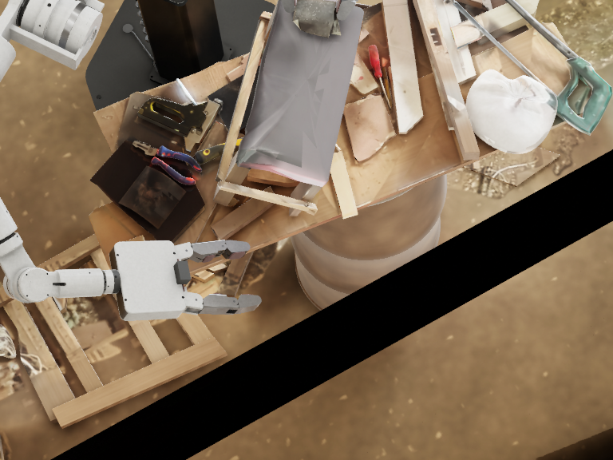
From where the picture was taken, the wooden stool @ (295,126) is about 3.1 metres away.
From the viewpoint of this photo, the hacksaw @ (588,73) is 3.4 metres away.
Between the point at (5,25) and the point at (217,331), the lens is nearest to the point at (5,25).
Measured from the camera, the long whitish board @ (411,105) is 3.4 metres away.
